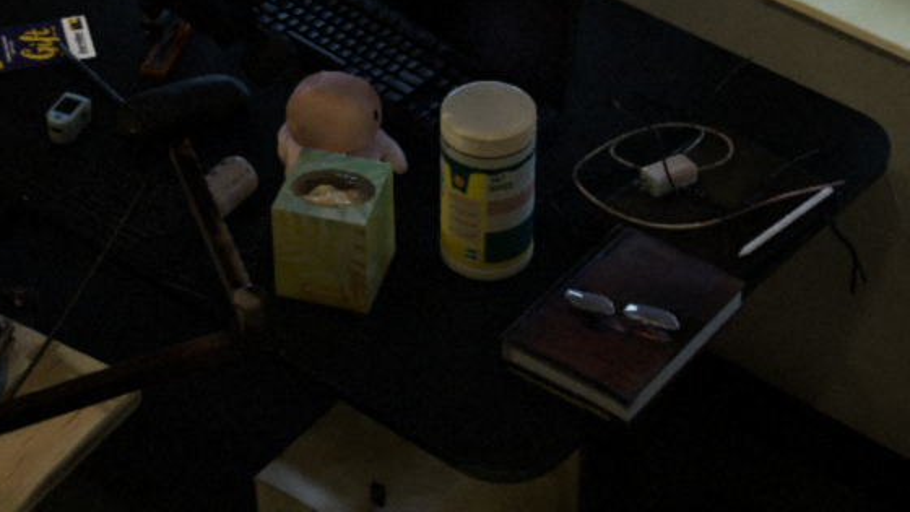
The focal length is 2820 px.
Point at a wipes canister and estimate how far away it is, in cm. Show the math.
Position in the image: (491, 249)
Opposite edges: (440, 206), (532, 208)
Span in pixels = sqrt((532 - 440)**2 + (208 - 206)**2) = 92 px
Actual span ~ 10.6 cm
Depth = focal length * actual span / span in pixels = 2820 * 10.6 / 92 = 324.9 cm
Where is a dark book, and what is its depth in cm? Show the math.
Position in the image: (658, 270)
Opposite edges: (569, 270), (679, 375)
Span in pixels = sqrt((679 - 569)**2 + (375 - 270)**2) = 152 px
Actual span ~ 17.6 cm
Depth = focal length * actual span / span in pixels = 2820 * 17.6 / 152 = 326.5 cm
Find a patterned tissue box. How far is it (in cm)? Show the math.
Position in the image: (350, 200)
Opposite edges: (319, 303), (346, 156)
Span in pixels = sqrt((346 - 319)**2 + (303 - 156)**2) = 149 px
Actual span ~ 17.1 cm
Depth = focal length * actual span / span in pixels = 2820 * 17.1 / 149 = 323.6 cm
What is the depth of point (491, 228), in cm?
320.7
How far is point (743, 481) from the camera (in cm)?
399.8
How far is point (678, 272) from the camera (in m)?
3.189
